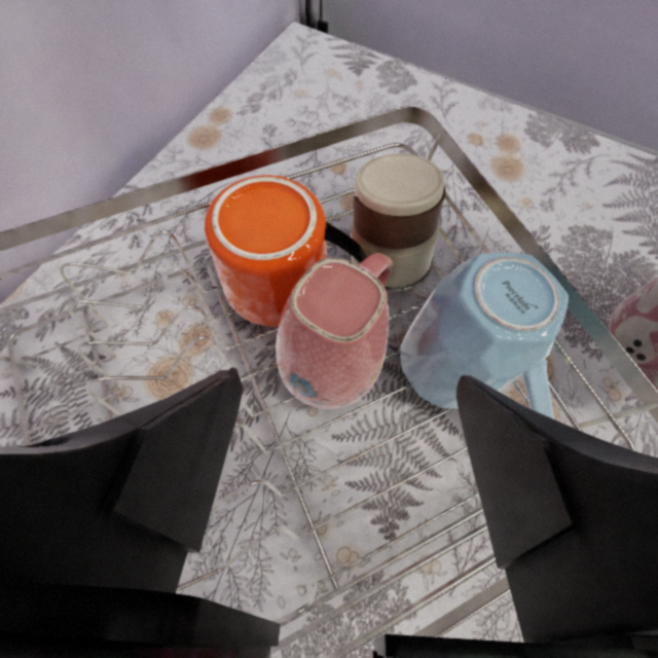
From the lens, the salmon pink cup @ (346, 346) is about 20.0 centimeters away.
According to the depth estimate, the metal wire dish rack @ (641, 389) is 21.9 centimeters from the camera.
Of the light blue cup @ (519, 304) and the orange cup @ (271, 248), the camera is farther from the orange cup.
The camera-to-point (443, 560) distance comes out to 27.6 centimeters.
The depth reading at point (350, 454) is 30.3 centimeters.
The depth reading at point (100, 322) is 34.4 centimeters.
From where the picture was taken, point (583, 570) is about 7.3 centimeters away.
